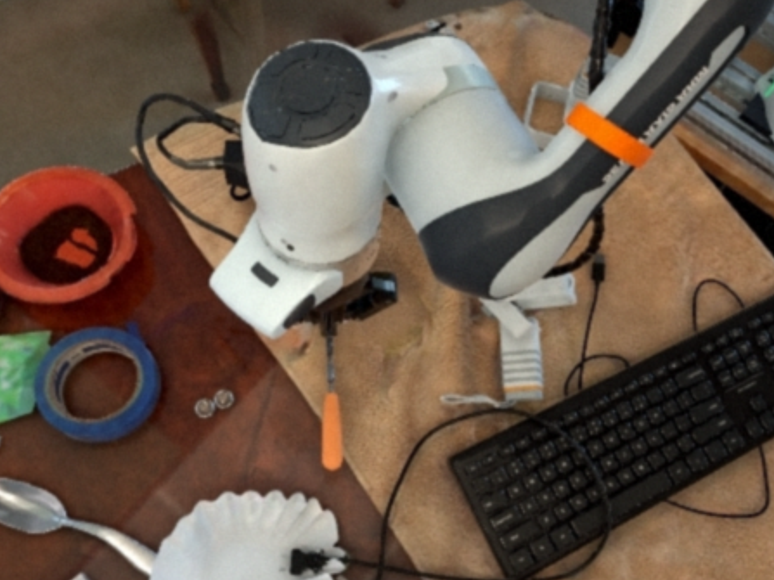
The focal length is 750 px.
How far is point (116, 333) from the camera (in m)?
0.730
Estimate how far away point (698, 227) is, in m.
0.884
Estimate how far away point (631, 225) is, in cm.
87.4
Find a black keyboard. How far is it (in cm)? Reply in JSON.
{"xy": [712, 378], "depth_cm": 80.0}
